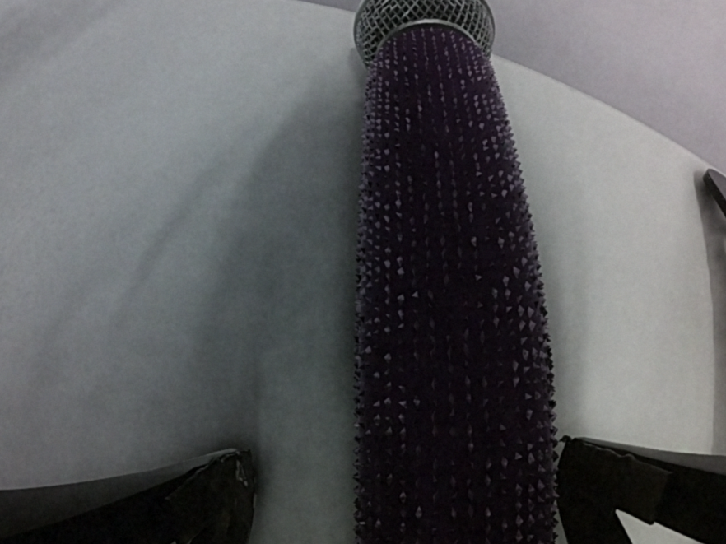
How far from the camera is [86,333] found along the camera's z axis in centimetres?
9.1

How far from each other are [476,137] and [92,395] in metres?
0.11

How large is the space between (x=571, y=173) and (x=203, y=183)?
132 millimetres

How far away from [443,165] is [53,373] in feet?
0.35

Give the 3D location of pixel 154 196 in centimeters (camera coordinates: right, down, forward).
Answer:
(-6.3, -2.3, 11.4)

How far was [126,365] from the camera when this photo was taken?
8.9cm

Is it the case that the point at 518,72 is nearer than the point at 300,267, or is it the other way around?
the point at 300,267

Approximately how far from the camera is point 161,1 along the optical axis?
176 mm

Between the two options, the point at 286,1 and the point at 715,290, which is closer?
the point at 715,290

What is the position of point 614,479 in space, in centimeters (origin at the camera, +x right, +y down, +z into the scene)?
(4.2, 3.5, 5.5)

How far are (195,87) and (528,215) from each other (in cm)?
12.9

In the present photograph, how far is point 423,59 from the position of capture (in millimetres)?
95

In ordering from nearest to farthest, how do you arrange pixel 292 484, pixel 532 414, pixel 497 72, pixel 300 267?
pixel 532 414 → pixel 292 484 → pixel 300 267 → pixel 497 72

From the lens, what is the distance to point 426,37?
0.10m

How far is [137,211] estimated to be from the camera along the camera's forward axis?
0.363 ft

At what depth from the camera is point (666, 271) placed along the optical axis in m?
0.13

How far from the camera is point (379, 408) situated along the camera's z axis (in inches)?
2.58
